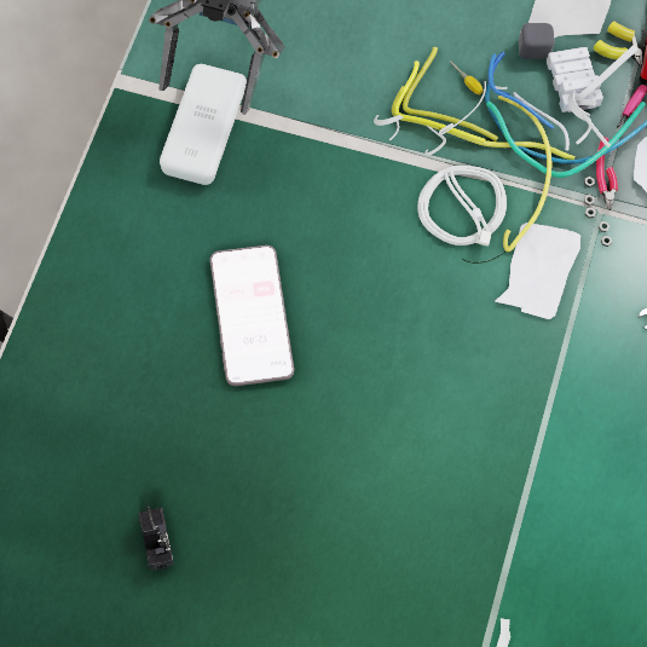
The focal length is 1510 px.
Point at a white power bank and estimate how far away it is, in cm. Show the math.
Position in the image: (184, 160)
Endpoints: (176, 114), (229, 133)
Size in pixels = √((229 - 176)² + (133 - 114)²) = 56 px
Real size ≈ 6.8 cm
Depth = focal length × real size / size in pixels = 1510 × 6.8 / 56 = 183.4 cm
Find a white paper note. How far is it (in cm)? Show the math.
Position in the image: (541, 272)
Endpoints: (512, 258), (567, 279)
Size in pixels = √((567 - 512)² + (279 - 258)²) = 59 px
Real size ≈ 6.8 cm
Depth = focal length × real size / size in pixels = 1510 × 6.8 / 59 = 174.0 cm
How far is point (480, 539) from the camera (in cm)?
165.2
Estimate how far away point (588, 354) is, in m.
1.742
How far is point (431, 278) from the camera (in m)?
1.774
